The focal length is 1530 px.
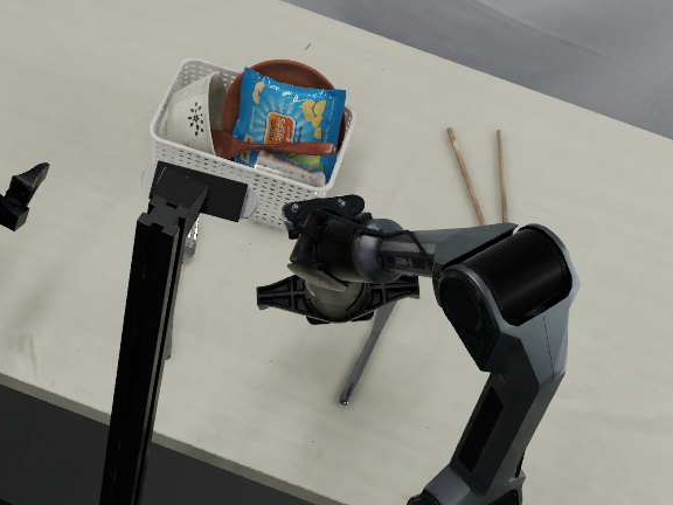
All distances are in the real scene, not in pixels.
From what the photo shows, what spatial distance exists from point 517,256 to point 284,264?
0.593 meters

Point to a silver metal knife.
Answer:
(355,373)

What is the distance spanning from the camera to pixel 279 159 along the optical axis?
1.759 meters

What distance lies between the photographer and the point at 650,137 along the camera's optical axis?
1.999 m

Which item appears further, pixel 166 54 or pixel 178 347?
pixel 166 54

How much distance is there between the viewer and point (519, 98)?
6.561ft

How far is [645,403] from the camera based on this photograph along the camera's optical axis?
1718 mm

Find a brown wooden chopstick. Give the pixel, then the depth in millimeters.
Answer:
(476, 201), 1859 millimeters

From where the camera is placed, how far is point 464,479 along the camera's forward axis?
4.417ft

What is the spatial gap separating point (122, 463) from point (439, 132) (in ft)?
2.453

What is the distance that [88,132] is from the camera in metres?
1.823

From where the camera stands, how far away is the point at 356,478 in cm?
158.5

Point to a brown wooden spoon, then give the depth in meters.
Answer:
[220,142], 1.815 meters

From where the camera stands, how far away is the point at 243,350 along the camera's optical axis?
1.663m

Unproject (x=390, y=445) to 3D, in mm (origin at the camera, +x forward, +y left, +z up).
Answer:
(1619, -57, -204)

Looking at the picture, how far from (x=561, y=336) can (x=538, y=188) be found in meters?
0.711

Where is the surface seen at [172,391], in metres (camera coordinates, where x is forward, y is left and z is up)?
(1.612, 0.173, -0.146)

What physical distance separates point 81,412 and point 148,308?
45.4 centimetres

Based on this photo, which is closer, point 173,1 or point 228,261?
point 228,261

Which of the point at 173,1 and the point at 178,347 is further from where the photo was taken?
the point at 173,1
